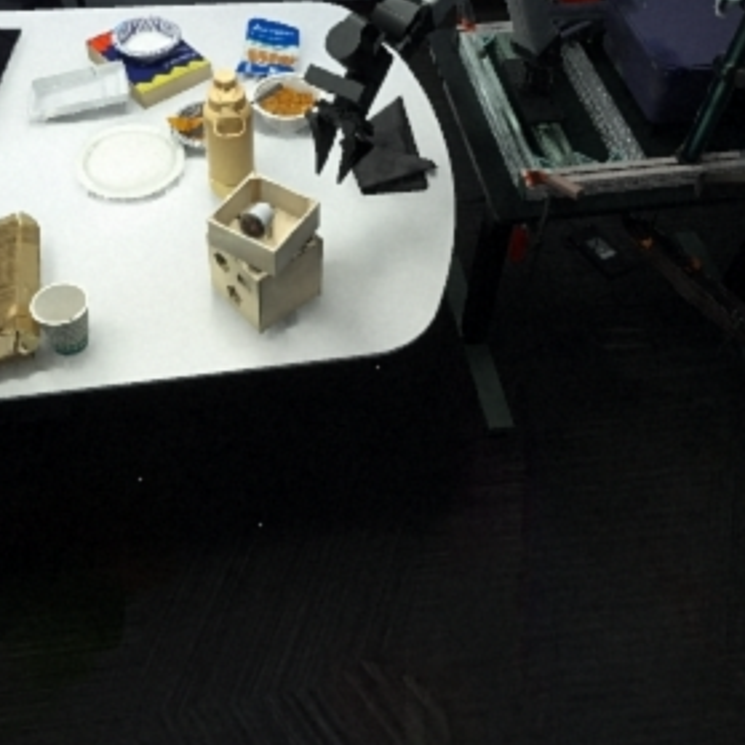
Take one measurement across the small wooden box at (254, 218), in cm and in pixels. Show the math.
Actual size: about 14.5 cm
Endpoints: (224, 203), (303, 242)
Size in pixels = sqrt((303 - 224)^2 + (242 - 203)^2) = 88 px
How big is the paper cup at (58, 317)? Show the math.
Actual size: about 11.6 cm
Endpoints: (58, 283), (58, 354)
Size in pixels = 354 - 283 = 71 px
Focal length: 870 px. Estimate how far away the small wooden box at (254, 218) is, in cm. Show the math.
Distance from the camera = focal length * actual size / size in pixels = 870 * 14.5 / 88 = 143.4 cm
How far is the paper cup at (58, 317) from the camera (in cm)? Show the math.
Distance from the camera = focal length * actual size / size in pixels = 870 * 11.6 / 71 = 142.1 cm
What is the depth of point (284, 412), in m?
2.220
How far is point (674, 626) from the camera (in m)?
1.871
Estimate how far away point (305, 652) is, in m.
1.831
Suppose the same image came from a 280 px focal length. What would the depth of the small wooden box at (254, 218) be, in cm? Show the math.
Distance from the camera = focal length * actual size / size in pixels = 280 * 14.5 / 88 = 46.1 cm
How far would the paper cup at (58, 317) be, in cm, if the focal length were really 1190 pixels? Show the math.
Distance from the camera = focal length * actual size / size in pixels = 1190 * 11.6 / 71 = 194.4 cm
